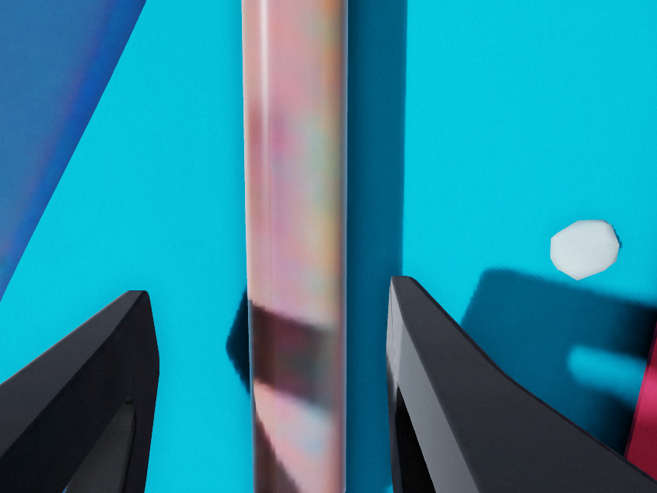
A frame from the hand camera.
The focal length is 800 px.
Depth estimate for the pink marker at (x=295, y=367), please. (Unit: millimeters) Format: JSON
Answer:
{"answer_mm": 114}
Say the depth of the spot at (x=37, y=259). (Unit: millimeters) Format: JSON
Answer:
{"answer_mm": 125}
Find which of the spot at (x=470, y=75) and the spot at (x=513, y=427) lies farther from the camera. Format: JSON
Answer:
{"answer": "spot at (x=470, y=75)"}
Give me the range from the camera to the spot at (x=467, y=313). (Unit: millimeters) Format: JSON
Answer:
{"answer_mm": 127}
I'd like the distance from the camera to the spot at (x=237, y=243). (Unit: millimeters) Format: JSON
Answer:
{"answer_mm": 124}
